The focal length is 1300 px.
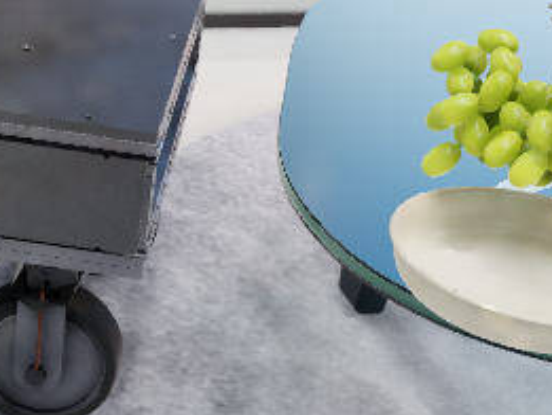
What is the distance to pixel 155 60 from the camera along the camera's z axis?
122.7cm

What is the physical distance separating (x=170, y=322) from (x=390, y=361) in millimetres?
263

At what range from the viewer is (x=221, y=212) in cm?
181.4

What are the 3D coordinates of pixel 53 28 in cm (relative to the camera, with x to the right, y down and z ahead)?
(-21.7, -17.5, 126.7)

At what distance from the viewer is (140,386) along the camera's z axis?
1403mm

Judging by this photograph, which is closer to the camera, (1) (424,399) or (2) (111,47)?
(2) (111,47)

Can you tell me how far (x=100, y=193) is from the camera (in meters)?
1.092

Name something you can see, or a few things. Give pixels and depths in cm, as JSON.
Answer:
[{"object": "off-white dish", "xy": [508, 291], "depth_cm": 89.5}]

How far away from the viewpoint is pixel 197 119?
6.970 ft

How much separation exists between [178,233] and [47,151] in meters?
0.668

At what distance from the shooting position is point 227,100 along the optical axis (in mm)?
2221

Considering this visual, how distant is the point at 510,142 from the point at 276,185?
1052mm

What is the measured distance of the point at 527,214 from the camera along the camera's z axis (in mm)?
976

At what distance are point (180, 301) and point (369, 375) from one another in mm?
252

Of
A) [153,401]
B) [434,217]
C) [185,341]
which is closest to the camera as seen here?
[434,217]

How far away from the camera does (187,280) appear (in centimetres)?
162.7

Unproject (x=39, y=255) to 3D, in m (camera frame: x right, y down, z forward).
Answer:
(-0.206, 0.041, 1.123)
